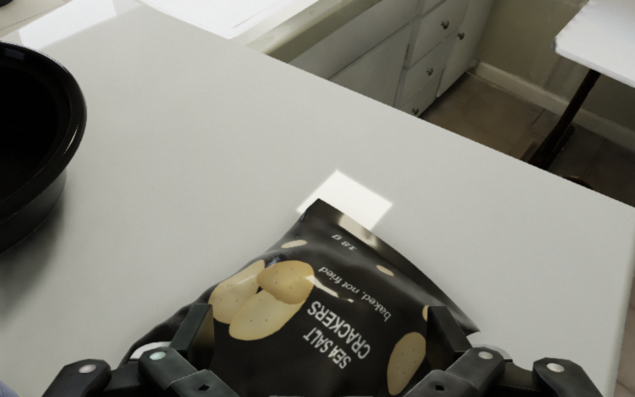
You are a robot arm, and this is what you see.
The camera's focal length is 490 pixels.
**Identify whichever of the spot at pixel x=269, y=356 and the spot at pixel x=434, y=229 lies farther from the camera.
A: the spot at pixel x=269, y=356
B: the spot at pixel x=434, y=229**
B: the spot at pixel x=434, y=229

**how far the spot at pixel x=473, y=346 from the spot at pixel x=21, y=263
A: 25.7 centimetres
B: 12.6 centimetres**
A: 25.7 centimetres

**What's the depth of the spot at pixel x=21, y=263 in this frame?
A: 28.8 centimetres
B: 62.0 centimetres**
A: 28.8 centimetres

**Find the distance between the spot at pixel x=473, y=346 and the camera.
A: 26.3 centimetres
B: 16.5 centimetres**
B: 16.5 centimetres

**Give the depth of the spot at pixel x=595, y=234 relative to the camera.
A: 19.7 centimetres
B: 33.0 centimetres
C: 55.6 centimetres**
B: 33.0 centimetres

